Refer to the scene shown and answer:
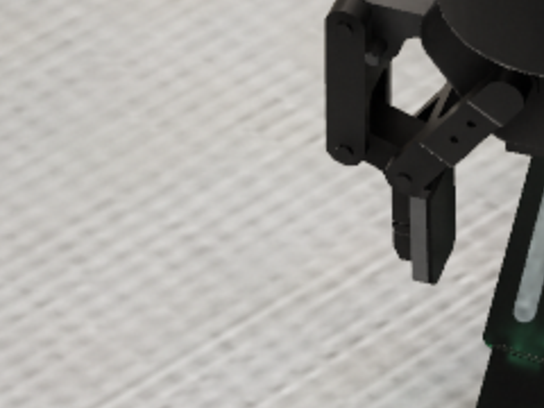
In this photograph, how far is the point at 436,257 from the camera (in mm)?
1215

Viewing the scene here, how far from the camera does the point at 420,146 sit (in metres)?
1.179

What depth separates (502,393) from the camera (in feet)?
4.178

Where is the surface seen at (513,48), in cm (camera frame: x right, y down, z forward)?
(6.5, -4.2, 110.5)

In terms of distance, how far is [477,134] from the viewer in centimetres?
116.1

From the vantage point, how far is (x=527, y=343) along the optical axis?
50.32 inches

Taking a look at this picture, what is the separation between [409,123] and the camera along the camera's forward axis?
47.12 inches

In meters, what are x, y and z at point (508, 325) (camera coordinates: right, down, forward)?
(0.074, 0.038, 1.281)

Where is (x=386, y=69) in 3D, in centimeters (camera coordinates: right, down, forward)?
(3.3, -3.9, 119.1)

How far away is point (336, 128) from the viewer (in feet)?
3.892

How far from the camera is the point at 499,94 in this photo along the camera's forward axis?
1.143 metres

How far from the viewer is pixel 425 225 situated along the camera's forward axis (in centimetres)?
120.2
